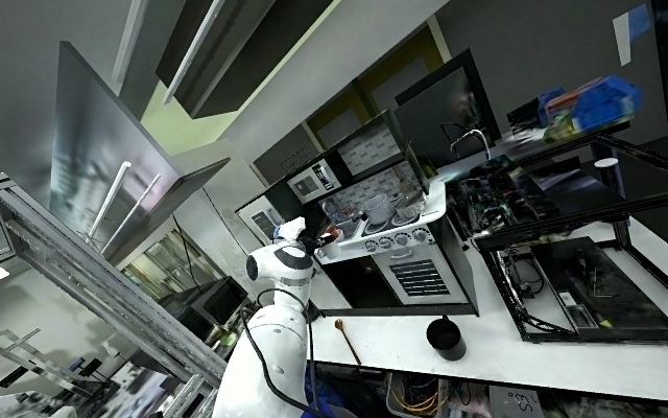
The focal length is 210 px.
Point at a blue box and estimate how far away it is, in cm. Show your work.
Position in the image: (594, 108)
Opposite edges: (596, 82), (611, 121)
Span in the image = sqrt((611 - 596)^2 + (121 - 82)^2) = 42 px
Physical span: about 13.7 cm
Depth = focal length * physical span / span in the image = 210 * 13.7 / 42 = 68.5 cm
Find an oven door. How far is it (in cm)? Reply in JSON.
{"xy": [421, 279], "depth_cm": 91.8}
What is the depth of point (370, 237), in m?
0.873
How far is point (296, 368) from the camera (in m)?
0.277
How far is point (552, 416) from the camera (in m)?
0.752
